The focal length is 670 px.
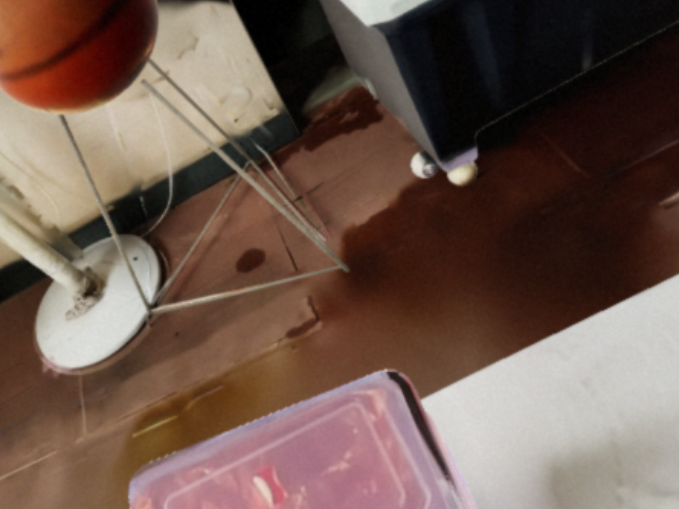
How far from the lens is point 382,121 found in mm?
1795

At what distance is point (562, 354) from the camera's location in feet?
1.667

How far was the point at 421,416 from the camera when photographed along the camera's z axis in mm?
330

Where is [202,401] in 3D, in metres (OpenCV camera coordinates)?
(-0.310, 0.324, 1.435)

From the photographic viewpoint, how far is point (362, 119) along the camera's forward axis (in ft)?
5.986

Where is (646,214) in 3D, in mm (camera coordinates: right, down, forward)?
(554, -77, 1390)

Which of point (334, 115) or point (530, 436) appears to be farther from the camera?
point (334, 115)

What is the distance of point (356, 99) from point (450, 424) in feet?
4.888

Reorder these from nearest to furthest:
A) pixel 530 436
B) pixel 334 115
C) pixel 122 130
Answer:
pixel 530 436 < pixel 122 130 < pixel 334 115

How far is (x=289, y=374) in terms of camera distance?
1.411m

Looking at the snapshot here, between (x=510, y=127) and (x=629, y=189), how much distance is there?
1.025 feet

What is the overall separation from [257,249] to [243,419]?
0.459m

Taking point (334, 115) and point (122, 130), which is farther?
point (334, 115)

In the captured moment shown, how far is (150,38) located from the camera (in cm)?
103.5

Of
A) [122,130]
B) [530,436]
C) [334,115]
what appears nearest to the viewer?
[530,436]

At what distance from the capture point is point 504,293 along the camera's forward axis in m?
1.376

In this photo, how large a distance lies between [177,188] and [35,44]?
932mm

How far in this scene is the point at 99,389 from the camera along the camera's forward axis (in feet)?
5.076

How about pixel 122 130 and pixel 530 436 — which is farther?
pixel 122 130

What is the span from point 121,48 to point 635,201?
3.310 ft

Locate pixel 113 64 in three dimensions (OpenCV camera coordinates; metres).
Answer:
(-0.352, -0.295, 0.981)

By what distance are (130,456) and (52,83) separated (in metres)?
0.842

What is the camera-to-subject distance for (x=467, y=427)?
49.5 cm
